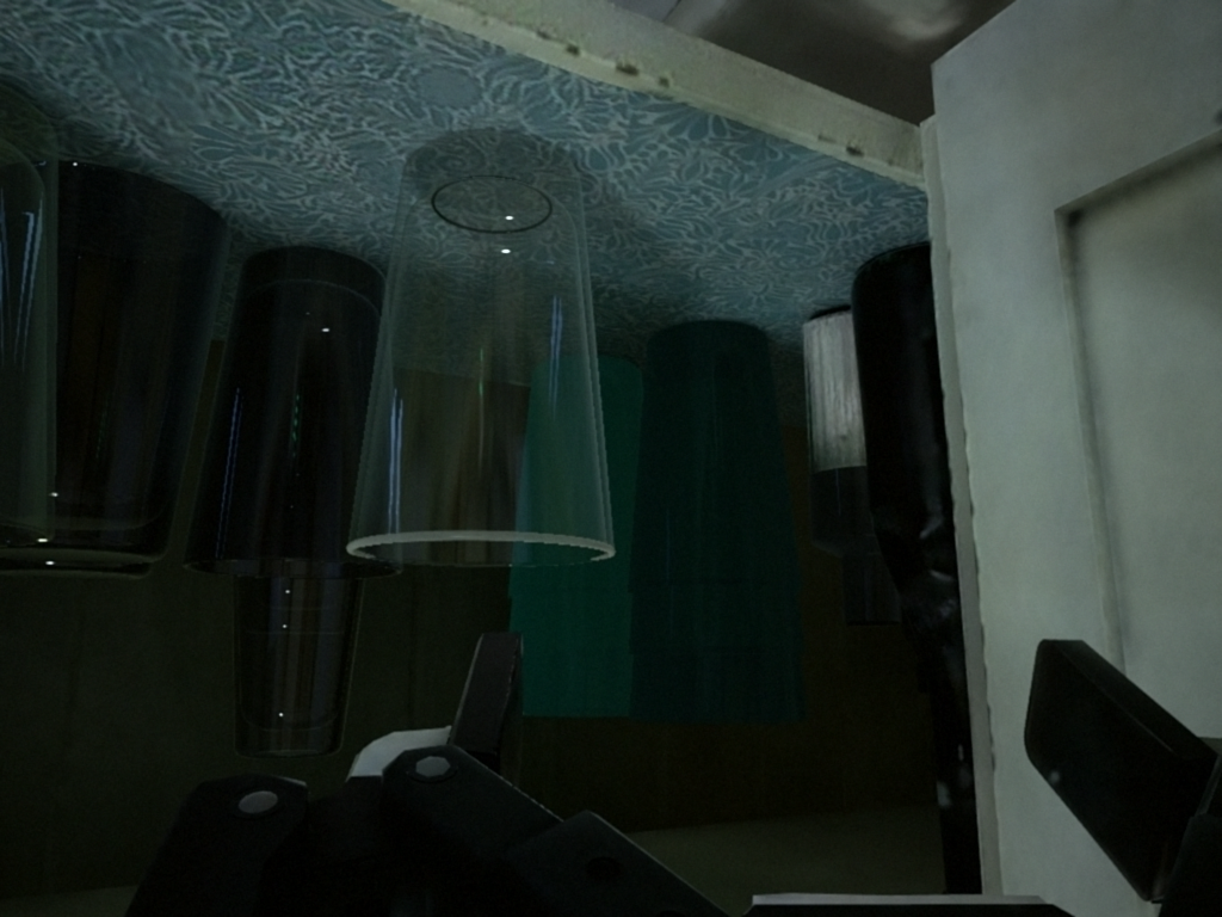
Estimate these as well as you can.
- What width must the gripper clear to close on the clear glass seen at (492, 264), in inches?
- 2.8 in
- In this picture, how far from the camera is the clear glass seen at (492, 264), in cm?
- 29.6 cm
